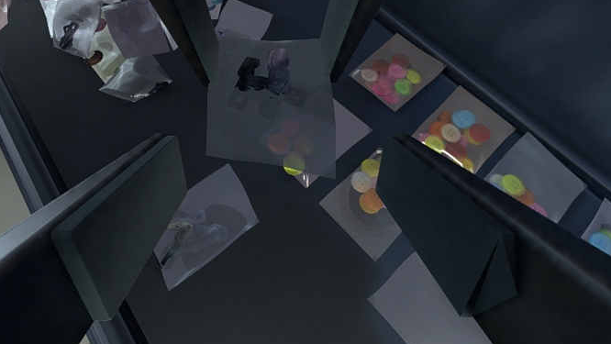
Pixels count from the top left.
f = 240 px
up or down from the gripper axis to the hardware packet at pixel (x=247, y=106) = Up.
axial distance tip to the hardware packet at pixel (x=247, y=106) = 24mm.
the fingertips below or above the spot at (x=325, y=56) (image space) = Below.
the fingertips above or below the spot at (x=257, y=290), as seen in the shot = Above.
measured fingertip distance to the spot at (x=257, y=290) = 106mm.
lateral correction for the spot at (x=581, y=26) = Right.
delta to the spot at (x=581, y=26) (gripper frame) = 178mm to the right, 47mm up, 87mm forward.
